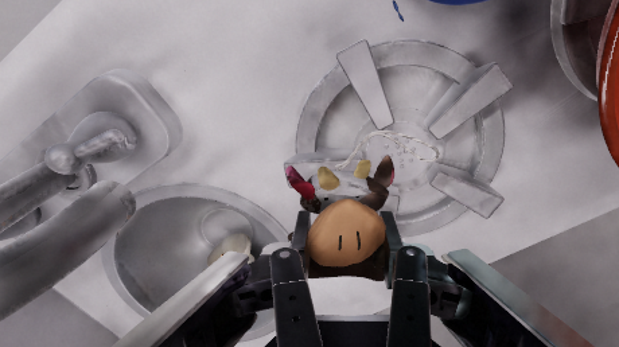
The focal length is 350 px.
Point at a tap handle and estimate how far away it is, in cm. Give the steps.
Location: (69, 158)
Edge pixels: (44, 154), (135, 128)
Apparent span = sqrt((135 - 44)^2 + (154 - 128)^2) = 95 px
Actual span: about 4.8 cm
Distance = focal length * actual span / apparent span = 350 * 4.8 / 95 = 17.7 cm
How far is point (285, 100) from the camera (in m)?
0.218
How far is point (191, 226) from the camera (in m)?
0.336
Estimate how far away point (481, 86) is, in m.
0.187
